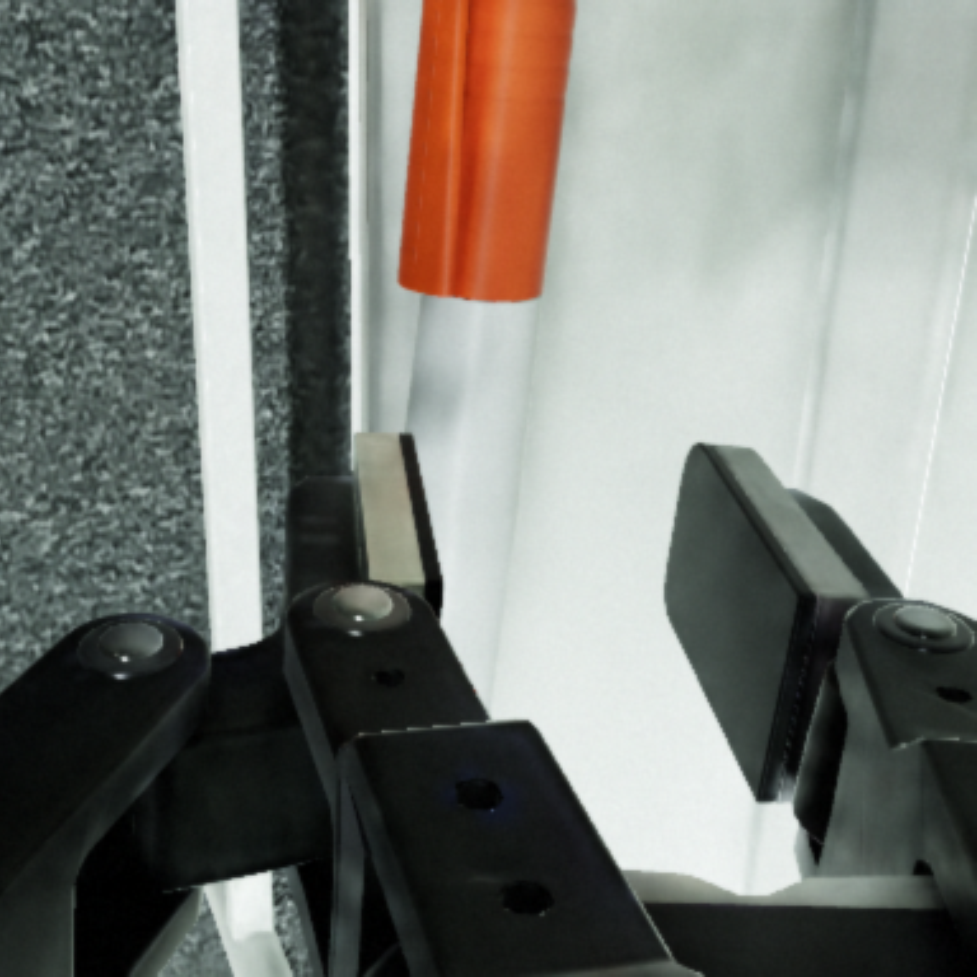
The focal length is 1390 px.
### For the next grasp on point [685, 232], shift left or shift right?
right

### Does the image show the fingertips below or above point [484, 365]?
below

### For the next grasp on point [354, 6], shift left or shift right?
left

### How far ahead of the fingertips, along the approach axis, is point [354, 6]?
2.2 cm

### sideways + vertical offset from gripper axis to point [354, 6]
2.0 cm left and 5.3 cm up

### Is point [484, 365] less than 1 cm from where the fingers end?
no

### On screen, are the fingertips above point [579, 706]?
yes

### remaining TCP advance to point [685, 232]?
4.8 cm

